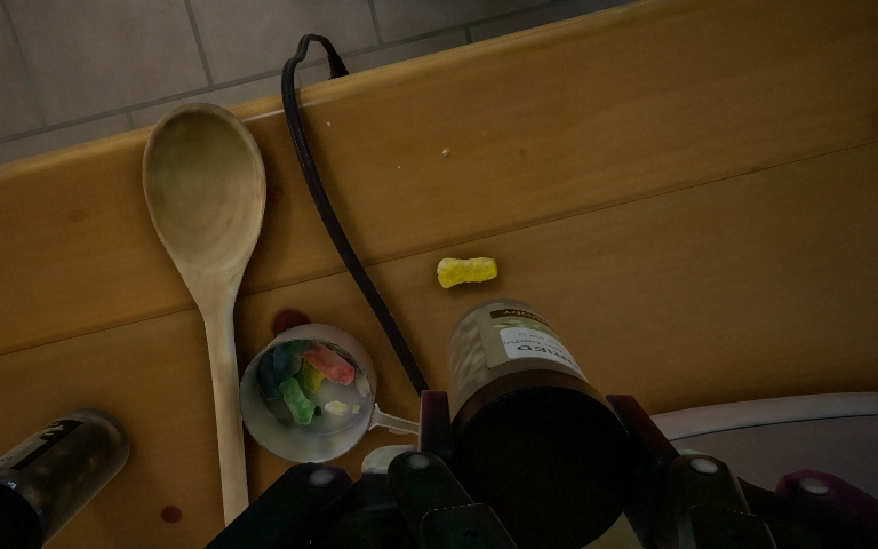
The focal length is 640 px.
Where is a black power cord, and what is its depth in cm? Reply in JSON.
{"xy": [288, 110], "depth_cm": 28.3}
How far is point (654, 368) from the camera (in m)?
0.32
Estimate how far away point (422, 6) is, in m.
1.11
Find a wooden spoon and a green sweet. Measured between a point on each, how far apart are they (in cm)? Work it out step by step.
Wooden spoon: at (189, 175), depth ≈ 28.8 cm
Green sweet: at (287, 389), depth ≈ 30.7 cm
Offset across the image ≈ 10.8 cm
Depth offset = 30.7 - 28.8 = 1.9 cm
Straight-line distance = √(offset across the image² + depth offset²) = √(10.8² + 1.9²) = 11.0 cm
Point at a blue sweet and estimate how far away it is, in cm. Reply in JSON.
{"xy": [271, 387], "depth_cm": 30.7}
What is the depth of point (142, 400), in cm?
31.9
